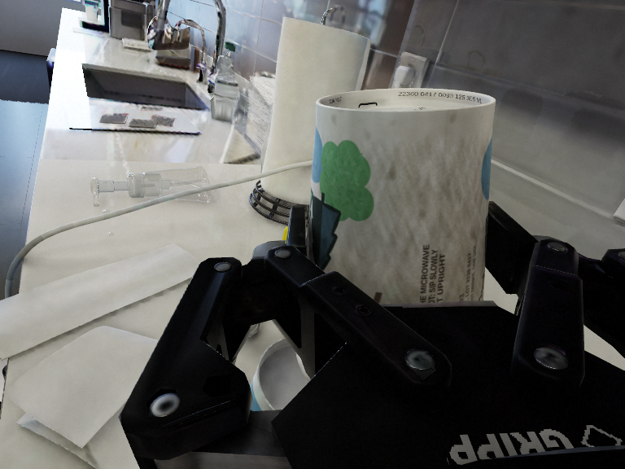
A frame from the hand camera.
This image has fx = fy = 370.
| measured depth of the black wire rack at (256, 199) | 69.4 cm |
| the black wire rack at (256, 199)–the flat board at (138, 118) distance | 55.7 cm |
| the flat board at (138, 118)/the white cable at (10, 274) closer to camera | The white cable |
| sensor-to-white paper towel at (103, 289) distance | 43.3 cm |
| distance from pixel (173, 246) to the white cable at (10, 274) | 19.2 cm |
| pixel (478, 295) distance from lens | 13.8 cm |
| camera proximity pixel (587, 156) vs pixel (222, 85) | Pixel (587, 156) |
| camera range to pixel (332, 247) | 13.1 cm |
